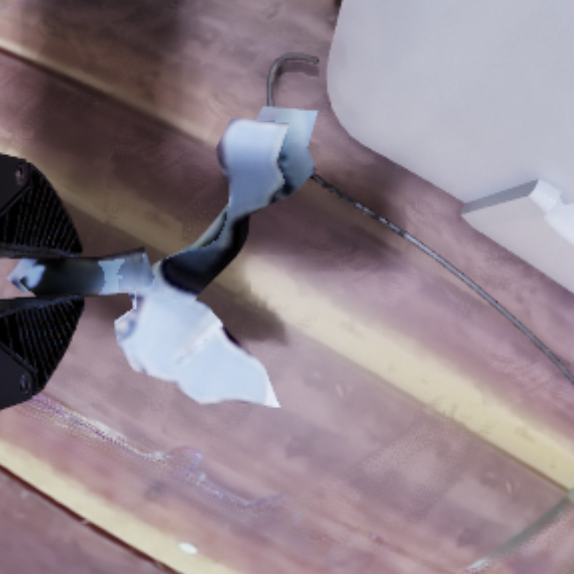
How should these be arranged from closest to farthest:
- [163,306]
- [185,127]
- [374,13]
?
1. [374,13]
2. [163,306]
3. [185,127]

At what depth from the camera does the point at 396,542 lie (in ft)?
0.944

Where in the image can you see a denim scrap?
[169, 340]

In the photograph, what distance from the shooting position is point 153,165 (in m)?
0.281

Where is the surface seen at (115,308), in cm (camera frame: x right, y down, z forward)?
(-9.1, 1.0, 28.5)

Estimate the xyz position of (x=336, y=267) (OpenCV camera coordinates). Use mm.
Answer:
(25, -10, 282)

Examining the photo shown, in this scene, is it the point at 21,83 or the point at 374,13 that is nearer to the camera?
the point at 374,13

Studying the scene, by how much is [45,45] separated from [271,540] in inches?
12.25

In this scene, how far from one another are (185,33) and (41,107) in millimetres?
89

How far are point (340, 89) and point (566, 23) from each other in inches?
5.71

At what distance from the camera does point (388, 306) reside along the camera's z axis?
0.926 feet

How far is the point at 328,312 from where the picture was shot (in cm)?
28.3

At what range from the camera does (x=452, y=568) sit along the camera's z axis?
0.944 feet

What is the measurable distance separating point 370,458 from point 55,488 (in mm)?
182

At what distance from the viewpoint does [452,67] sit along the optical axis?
142 mm

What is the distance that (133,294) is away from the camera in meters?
0.178

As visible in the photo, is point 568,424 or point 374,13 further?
point 568,424

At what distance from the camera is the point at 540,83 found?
0.401 feet
